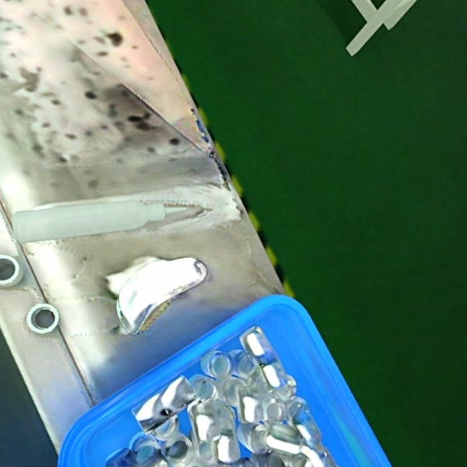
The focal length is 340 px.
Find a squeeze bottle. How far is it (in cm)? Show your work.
Pixel: (71, 217)
Edges: (13, 228), (180, 207)
Size in pixels = sqrt((180 - 13)^2 + (228 - 207)^2) = 168 px
Physical size: about 15.6 cm
Depth = focal length * physical size / size in pixels = 340 * 15.6 / 168 = 31.6 cm
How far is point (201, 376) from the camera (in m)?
0.325
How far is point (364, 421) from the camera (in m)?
0.360
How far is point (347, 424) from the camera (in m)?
0.368
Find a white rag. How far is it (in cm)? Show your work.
Pixel: (154, 282)
Edges: (119, 316), (191, 258)
Size in pixels = sqrt((191 - 119)^2 + (316 - 258)^2) = 92 px
Physical size: about 9.5 cm
Depth = focal length * physical size / size in pixels = 340 * 9.5 / 92 = 35.1 cm
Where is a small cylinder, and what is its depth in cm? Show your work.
Pixel: (14, 279)
Edges: (4, 254), (4, 286)
Size in pixels = 286 - 254 = 32 px
Physical size: about 2.6 cm
Depth = focal length * physical size / size in pixels = 340 * 2.6 / 32 = 27.6 cm
